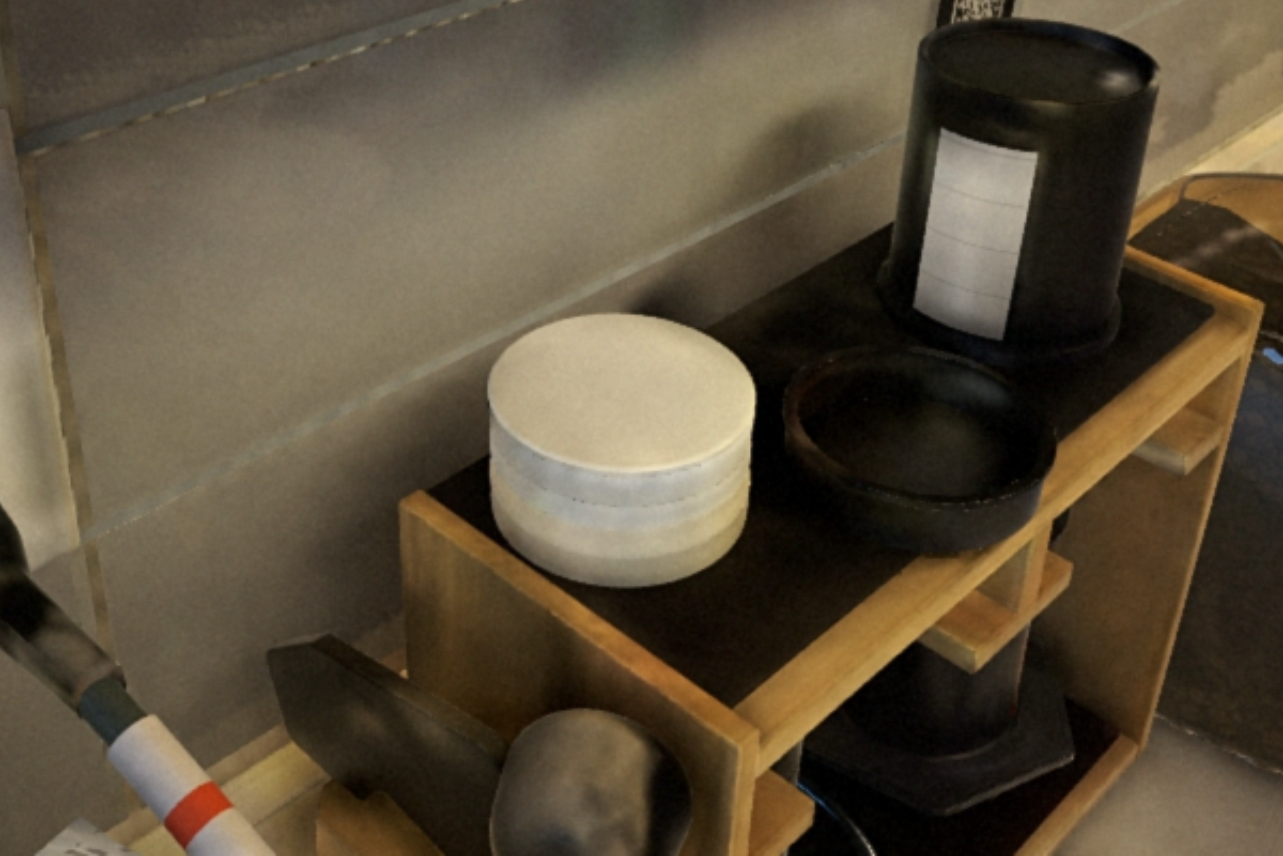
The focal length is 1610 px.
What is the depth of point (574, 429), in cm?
37.9
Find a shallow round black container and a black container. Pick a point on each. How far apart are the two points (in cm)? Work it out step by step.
Shallow round black container: pixel (954, 467), depth ≈ 42.6 cm
Black container: pixel (1033, 153), depth ≈ 44.0 cm
Difference in the image plane ≈ 8.7 cm
Depth difference = 44.0 - 42.6 = 1.4 cm
Distance = √(difference in the image plane² + depth difference²) = √(8.7² + 1.4²) = 8.8 cm
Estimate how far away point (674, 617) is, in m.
0.38
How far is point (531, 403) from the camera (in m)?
0.39
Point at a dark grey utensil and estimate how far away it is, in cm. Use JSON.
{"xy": [405, 739], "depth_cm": 37.5}
